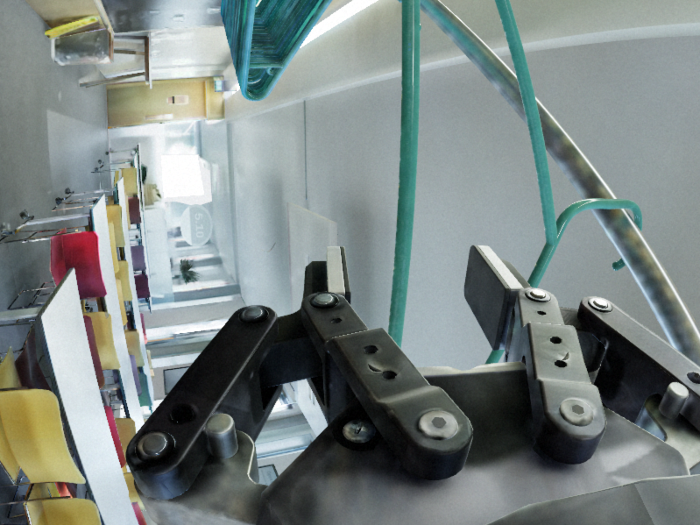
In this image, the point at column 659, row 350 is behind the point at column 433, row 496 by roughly 3.3 cm.
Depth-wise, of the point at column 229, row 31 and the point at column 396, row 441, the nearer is the point at column 396, row 441.
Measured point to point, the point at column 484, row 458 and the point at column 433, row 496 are 1.3 cm apart.
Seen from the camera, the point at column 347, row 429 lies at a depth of 8.1 cm.
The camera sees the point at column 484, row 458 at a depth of 7.4 cm.
